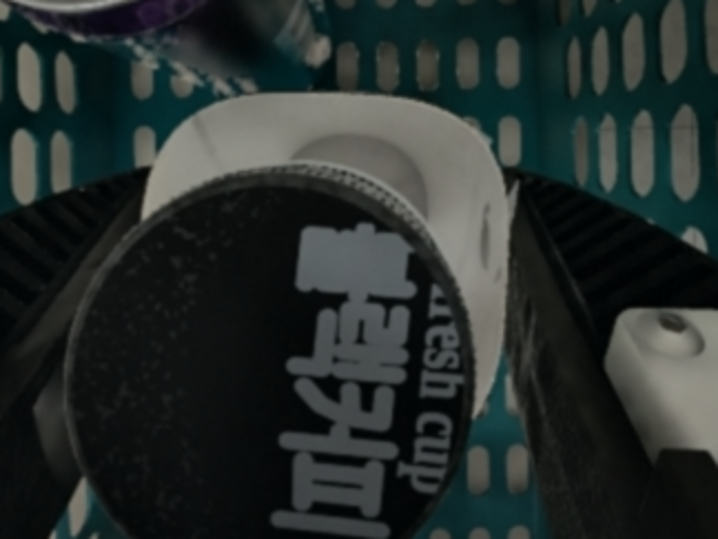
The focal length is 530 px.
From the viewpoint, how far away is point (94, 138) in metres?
0.218

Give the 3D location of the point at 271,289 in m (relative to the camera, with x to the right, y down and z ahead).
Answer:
(-0.008, 0.000, 0.050)

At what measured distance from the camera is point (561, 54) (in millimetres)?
195

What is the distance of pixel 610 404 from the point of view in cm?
6.5

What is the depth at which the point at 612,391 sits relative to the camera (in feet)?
0.219

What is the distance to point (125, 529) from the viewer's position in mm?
56

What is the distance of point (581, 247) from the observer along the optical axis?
0.094 m

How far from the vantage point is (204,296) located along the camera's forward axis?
0.051 m

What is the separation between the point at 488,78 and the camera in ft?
0.728

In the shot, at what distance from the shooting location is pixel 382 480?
5.4 centimetres
